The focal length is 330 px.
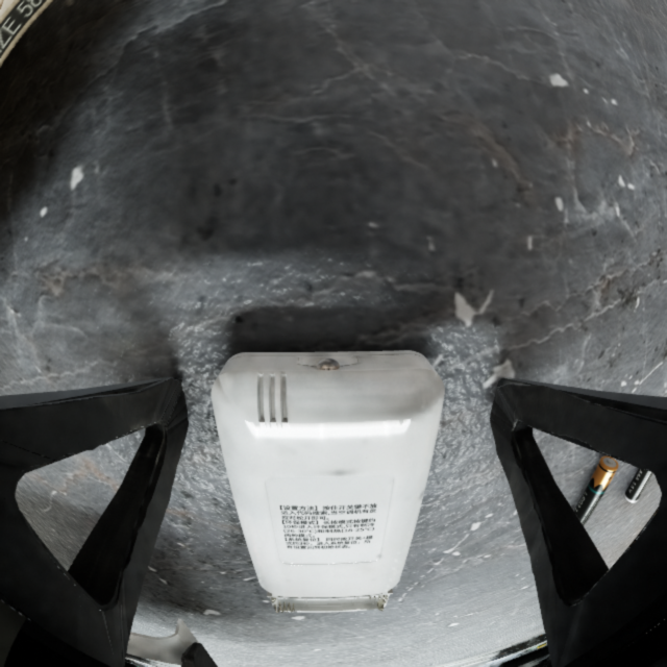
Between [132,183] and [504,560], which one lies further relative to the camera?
[504,560]

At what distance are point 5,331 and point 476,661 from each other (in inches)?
19.71

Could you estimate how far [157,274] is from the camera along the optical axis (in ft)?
0.25

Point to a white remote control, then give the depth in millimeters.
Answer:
(347, 466), 73 millimeters

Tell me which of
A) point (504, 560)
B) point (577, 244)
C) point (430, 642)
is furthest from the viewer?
point (430, 642)

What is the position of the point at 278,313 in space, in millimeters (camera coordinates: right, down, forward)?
(-13, -5, 80)

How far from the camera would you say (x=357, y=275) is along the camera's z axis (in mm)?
78

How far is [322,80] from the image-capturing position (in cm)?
6.2

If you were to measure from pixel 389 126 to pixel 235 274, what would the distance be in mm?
51

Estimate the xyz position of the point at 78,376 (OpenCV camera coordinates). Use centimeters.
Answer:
(-8.2, 1.4, 8.4)

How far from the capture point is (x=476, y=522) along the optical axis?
112 millimetres

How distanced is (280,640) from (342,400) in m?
0.21

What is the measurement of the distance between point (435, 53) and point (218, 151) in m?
0.06

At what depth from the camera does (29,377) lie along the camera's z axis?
0.08 metres

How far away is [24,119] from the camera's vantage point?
5.5 centimetres

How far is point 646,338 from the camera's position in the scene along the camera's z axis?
0.291 ft

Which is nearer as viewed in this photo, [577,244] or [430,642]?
[577,244]

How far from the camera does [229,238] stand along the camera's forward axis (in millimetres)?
74
